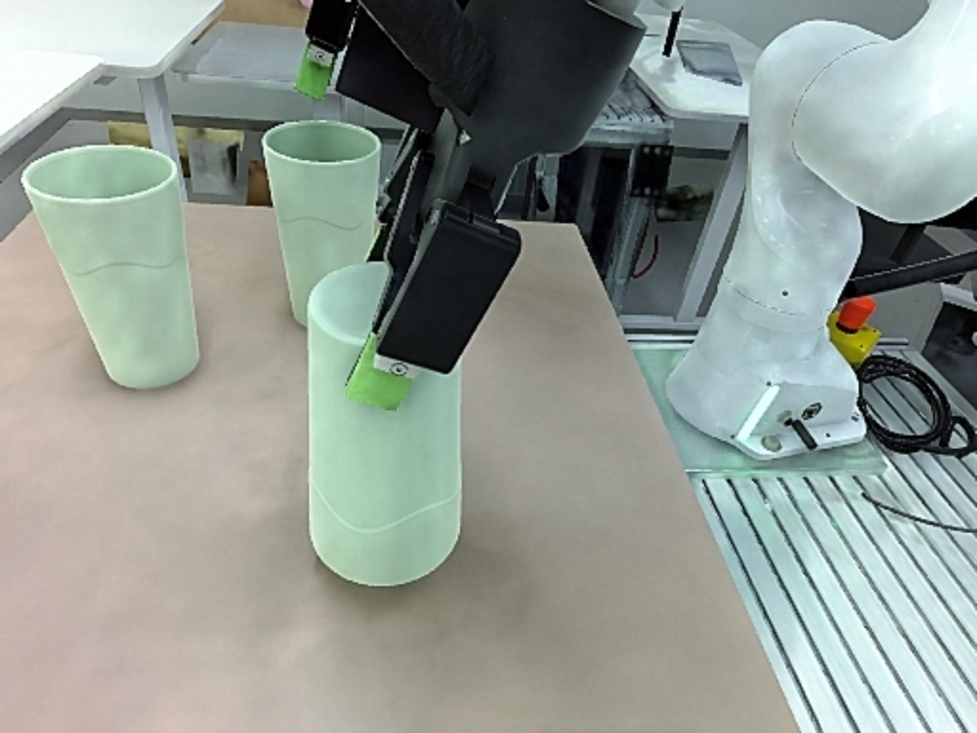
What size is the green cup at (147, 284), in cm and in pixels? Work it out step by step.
Actual size ≈ 17.2 cm
Opposite edges: (87, 147), (186, 374)
Size in the image = √((186 - 87)² + (374 - 147)²) = 248 px
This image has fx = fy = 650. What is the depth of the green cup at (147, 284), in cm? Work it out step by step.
Depth = focal length · actual size / size in the image = 650 · 17.2 / 248 = 45.1 cm
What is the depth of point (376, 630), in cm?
36.7
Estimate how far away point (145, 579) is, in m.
0.376
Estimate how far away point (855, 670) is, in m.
0.540
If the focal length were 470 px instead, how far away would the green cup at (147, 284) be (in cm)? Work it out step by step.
Depth = focal length · actual size / size in the image = 470 · 17.2 / 248 = 32.6 cm
